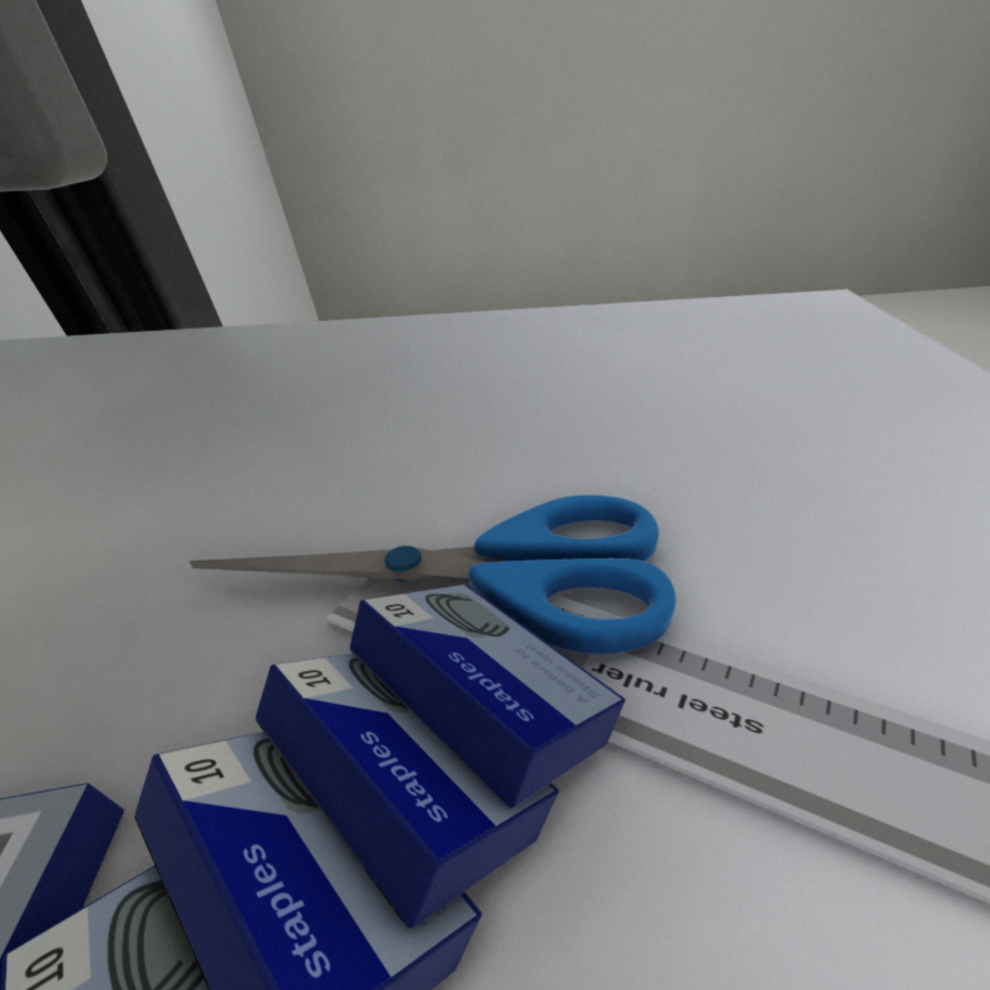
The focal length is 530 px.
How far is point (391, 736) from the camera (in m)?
0.092
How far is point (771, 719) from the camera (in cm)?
11.4
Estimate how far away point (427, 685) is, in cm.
9.7
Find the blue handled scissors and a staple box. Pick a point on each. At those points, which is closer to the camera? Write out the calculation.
Blue handled scissors: pixel (518, 550), depth ≈ 14.7 cm
Staple box: pixel (423, 811), depth ≈ 7.9 cm
Compare the depths: 7.9 < 14.7
Closer to the camera: staple box
